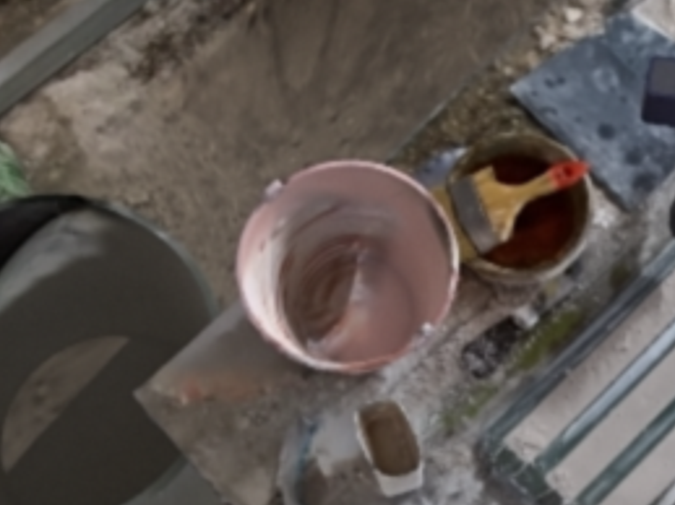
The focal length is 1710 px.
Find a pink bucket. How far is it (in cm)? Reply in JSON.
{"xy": [389, 261], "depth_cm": 200.2}
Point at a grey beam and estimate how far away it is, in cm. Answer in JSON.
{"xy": [29, 66], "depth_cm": 279.1}
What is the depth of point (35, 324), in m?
2.580
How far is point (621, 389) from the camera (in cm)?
195.1
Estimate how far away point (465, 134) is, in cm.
206.4
